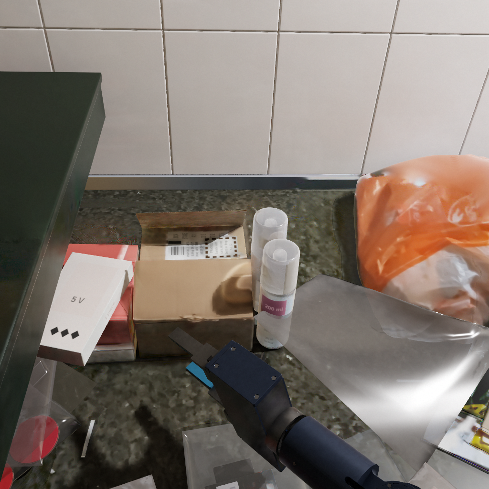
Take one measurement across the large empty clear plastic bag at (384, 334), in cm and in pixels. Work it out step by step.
Real span ~ 28.7 cm
Endpoints: (319, 273), (461, 408)
Span in the image = sqrt((461 - 319)**2 + (408 - 273)**2) = 196 px
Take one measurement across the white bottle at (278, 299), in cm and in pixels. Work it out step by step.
Real span ~ 5.1 cm
Endpoints: (259, 298), (294, 301)
Span in the image = sqrt((294 - 259)**2 + (301 - 298)**2) = 35 px
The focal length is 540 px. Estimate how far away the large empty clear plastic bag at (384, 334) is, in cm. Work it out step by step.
Distance from the camera = focal length * real span / span in the image = 540 * 28.7 / 196 = 79.1 cm
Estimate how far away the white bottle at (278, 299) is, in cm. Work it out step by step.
Distance from the camera = focal length * real span / span in the image = 540 * 5.1 / 35 = 78.7 cm
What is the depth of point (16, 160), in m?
0.746
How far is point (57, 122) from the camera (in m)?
0.826
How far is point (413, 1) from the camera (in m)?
0.913
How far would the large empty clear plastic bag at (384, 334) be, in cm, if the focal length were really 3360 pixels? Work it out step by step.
Distance from the camera = focal length * real span / span in the image = 3360 * 28.7 / 196 = 492.0 cm
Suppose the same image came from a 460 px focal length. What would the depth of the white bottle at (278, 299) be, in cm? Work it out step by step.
Distance from the camera = focal length * real span / span in the image = 460 * 5.1 / 35 = 67.0 cm
